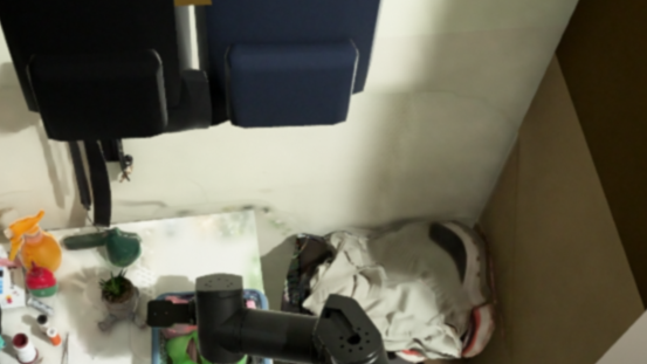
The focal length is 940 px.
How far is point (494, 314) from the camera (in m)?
2.04
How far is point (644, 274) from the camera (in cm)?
139.4
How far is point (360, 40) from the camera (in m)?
1.28
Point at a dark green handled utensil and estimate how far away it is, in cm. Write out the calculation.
Location: (119, 248)
Edges: (75, 235), (141, 254)
Span in pixels = sqrt((141 - 75)^2 + (254 - 235)^2) = 69 px
Real span ≈ 14.2 cm
Depth = focal length * real span / span in pixels = 940 * 14.2 / 69 = 193.4 cm
